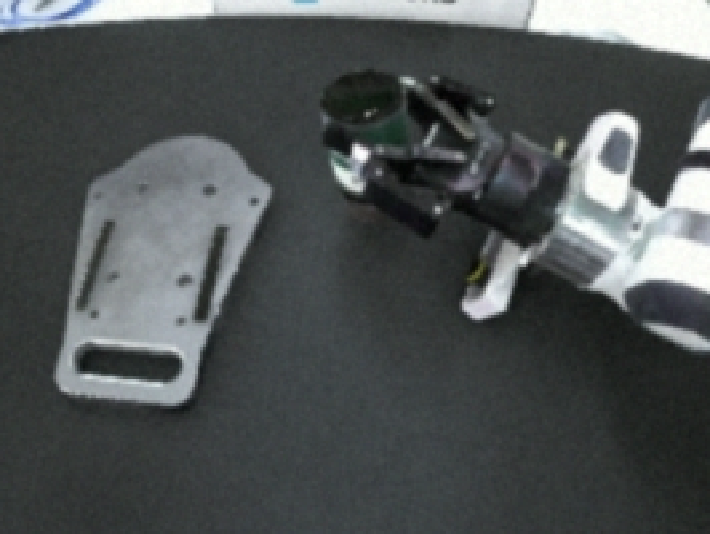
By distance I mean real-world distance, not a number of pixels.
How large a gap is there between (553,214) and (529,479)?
20.0cm

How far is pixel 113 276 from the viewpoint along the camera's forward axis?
52.0cm

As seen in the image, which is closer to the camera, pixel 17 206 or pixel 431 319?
pixel 431 319

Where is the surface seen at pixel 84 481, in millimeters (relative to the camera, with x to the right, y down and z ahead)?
(-216, 166, 429)

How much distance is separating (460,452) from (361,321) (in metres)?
0.136

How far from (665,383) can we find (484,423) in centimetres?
16.8

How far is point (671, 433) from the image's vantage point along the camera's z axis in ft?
1.453

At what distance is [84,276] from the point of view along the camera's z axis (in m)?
0.510

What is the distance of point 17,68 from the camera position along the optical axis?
71.8cm

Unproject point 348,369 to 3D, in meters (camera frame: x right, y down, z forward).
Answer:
(-0.006, 0.082, 0.483)

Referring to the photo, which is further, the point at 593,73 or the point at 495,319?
the point at 593,73

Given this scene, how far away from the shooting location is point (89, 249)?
1.725 ft

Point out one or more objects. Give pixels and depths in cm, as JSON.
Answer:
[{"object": "metal plate", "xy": [145, 217], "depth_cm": 54.5}, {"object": "bottle", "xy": [375, 108], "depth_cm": 42.0}]

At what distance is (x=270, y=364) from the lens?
48.6 centimetres

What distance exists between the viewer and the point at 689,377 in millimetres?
470

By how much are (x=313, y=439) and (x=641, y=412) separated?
269 millimetres

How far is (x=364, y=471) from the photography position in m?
0.436

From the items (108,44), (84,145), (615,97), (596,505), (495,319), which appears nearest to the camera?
(596,505)
